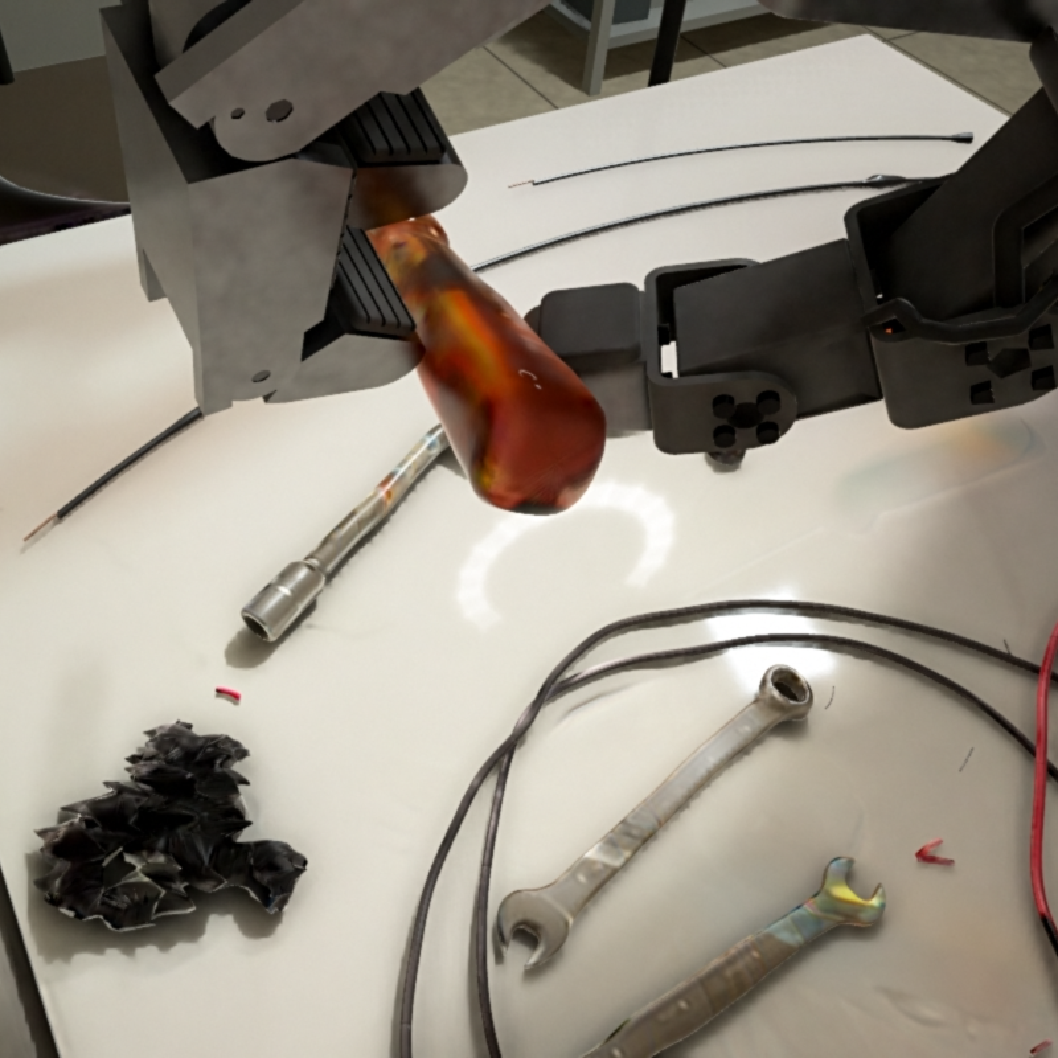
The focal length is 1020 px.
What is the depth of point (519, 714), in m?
0.344
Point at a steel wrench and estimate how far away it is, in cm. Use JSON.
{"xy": [761, 956], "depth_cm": 29.3}
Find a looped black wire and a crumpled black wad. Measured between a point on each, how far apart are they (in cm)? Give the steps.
Looped black wire: pixel (648, 656), depth ≈ 35.8 cm
Crumpled black wad: pixel (192, 788), depth ≈ 30.1 cm
Gap in the image plane ≈ 14.8 cm
Depth gap = 35.8 − 30.1 = 5.7 cm
Straight-line distance = √(gap in the image plane² + depth gap²) = √(14.8² + 5.7²) = 15.9 cm
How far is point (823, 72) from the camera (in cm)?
65.9
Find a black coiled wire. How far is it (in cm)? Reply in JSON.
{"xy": [489, 765], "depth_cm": 32.6}
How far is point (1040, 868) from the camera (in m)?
0.314
